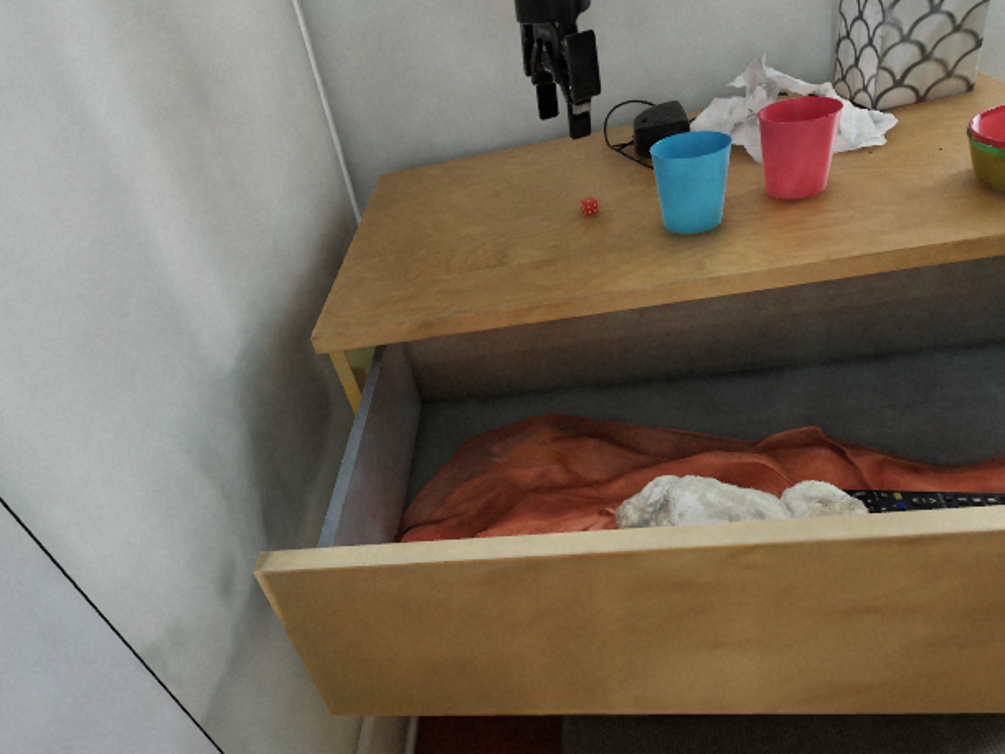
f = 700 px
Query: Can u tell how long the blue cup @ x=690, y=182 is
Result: 105 millimeters
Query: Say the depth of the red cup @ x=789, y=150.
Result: 694 millimeters
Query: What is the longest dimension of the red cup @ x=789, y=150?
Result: 106 millimeters
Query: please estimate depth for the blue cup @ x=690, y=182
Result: 678 millimeters
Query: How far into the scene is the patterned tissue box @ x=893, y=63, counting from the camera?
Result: 825 millimeters
